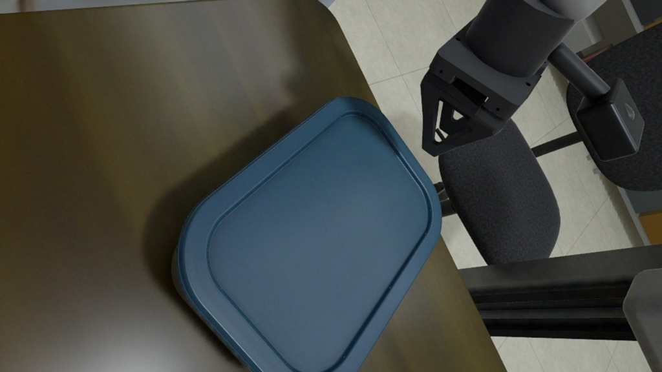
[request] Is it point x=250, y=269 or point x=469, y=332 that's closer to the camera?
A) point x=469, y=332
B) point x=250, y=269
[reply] B
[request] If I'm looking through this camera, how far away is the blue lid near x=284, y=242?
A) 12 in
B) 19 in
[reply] A
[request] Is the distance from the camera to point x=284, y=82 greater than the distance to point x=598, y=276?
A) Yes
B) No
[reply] B
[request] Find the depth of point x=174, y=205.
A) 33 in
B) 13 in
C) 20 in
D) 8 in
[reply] B
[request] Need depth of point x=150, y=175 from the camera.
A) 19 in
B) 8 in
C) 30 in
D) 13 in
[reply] D
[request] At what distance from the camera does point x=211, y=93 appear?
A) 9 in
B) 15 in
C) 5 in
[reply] B
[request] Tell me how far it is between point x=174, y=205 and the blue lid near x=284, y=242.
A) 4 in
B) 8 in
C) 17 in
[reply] A
